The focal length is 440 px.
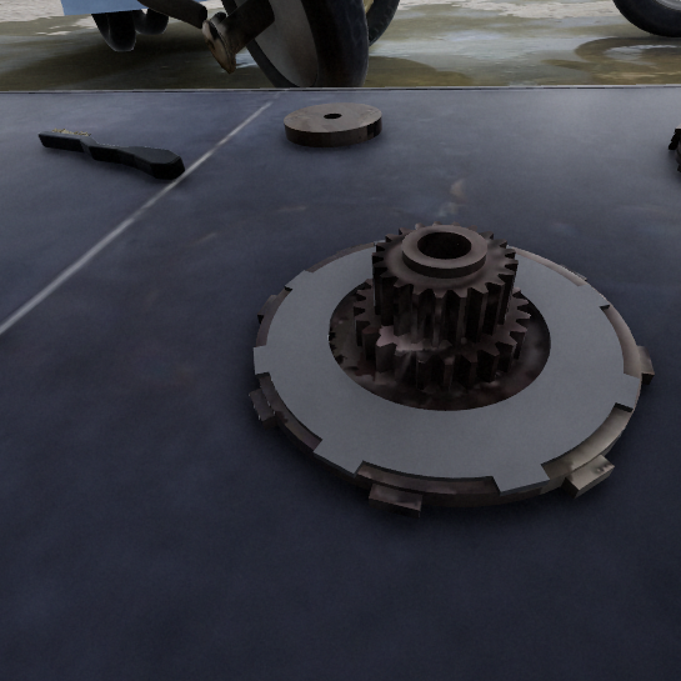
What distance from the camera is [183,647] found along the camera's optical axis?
8.2cm

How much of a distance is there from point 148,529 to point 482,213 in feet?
0.571

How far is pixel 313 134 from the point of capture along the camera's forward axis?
0.269 m

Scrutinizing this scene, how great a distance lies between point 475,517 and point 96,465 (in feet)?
0.301

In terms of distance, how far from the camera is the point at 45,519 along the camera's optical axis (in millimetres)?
104

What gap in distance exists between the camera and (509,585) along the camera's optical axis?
8.4 cm

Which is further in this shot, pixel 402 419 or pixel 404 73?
pixel 404 73

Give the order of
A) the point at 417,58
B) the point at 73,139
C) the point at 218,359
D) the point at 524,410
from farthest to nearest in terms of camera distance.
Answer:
the point at 417,58 → the point at 73,139 → the point at 218,359 → the point at 524,410

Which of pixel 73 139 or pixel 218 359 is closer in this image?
pixel 218 359

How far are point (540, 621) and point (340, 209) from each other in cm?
17.6

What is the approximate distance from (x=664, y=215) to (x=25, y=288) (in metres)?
0.262

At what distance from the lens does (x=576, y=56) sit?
3.830 feet

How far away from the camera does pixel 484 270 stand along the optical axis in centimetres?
11.0

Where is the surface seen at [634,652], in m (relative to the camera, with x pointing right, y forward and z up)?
(0.051, 0.075, -0.054)

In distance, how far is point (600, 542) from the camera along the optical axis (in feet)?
0.290

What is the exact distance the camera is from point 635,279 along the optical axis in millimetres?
152

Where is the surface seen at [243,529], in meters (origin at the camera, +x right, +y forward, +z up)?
(-0.021, 0.098, -0.041)
